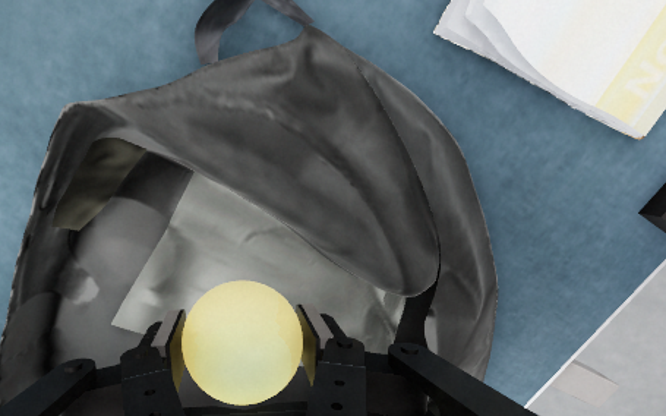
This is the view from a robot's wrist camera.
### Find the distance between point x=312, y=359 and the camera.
4.8 inches

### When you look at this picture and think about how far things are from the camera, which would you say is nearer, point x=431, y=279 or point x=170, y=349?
point x=170, y=349

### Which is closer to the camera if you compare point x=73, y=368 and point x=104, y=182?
point x=73, y=368

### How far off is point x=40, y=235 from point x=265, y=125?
5.7 inches

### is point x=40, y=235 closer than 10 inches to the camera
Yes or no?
yes

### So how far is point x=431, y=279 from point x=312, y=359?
4.8 inches

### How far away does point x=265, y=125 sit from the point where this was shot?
7.5 inches

